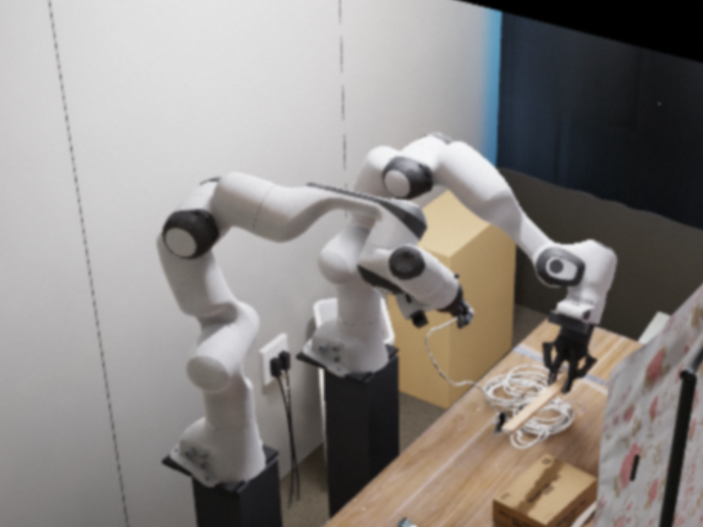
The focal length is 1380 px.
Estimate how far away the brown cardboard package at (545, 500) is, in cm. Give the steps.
True span ~ 15.7 cm
Opposite edges: (521, 474), (568, 525)
Span in pixels = sqrt((568 - 521)**2 + (525 - 474)**2) = 69 px
Depth = focal length * true span / span in pixels = 1380 * 15.7 / 69 = 314.0 cm
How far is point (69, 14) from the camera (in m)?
3.083
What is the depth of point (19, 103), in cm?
303.0
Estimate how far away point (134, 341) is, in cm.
362.1
